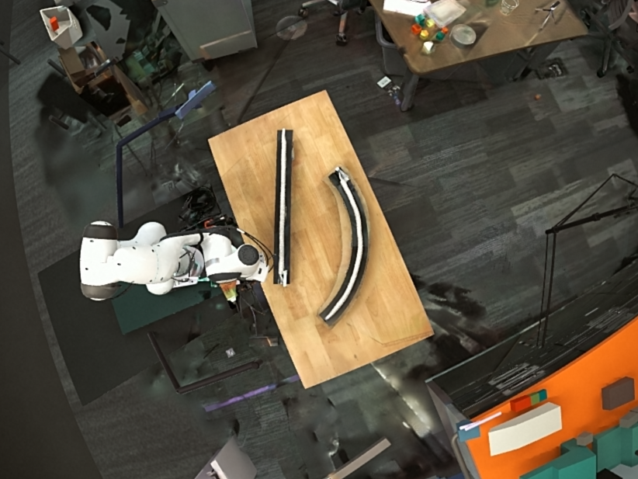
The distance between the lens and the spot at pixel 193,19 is 2.02 meters.
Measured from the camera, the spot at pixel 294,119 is 1.77 meters away.
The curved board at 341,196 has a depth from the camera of 1.65 meters.
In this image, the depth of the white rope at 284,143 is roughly 1.68 meters.
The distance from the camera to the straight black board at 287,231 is 1.64 meters.
